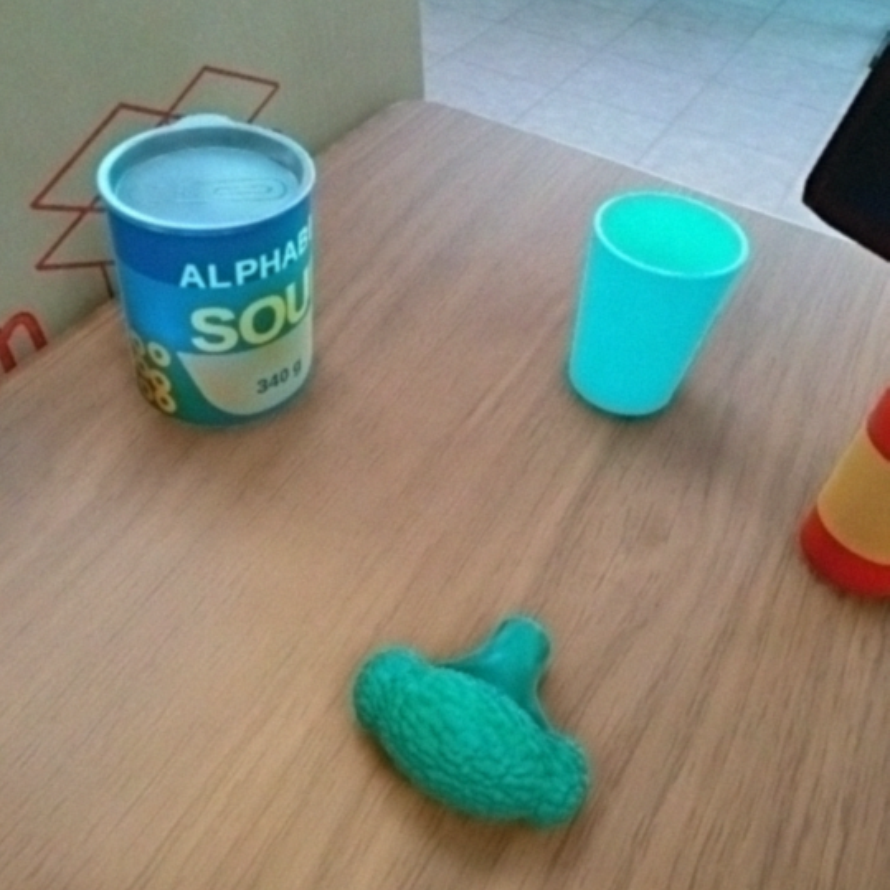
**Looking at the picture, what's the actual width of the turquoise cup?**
4.4 cm

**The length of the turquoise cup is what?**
7.6 cm

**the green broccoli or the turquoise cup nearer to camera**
The green broccoli

